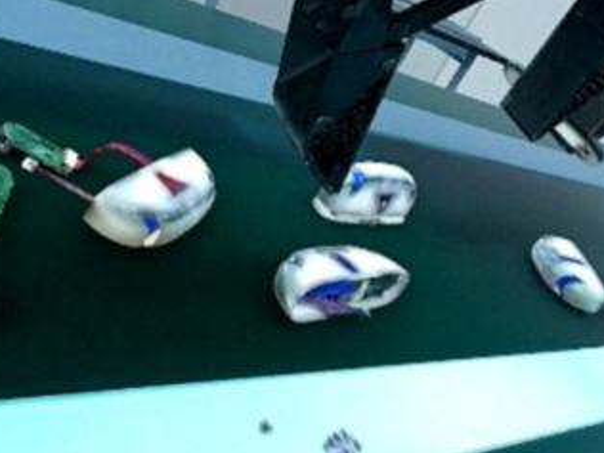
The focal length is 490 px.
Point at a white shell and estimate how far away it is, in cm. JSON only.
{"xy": [304, 272], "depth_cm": 26.4}
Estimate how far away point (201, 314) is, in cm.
24.6
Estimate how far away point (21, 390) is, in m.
0.180
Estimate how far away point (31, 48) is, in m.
0.404
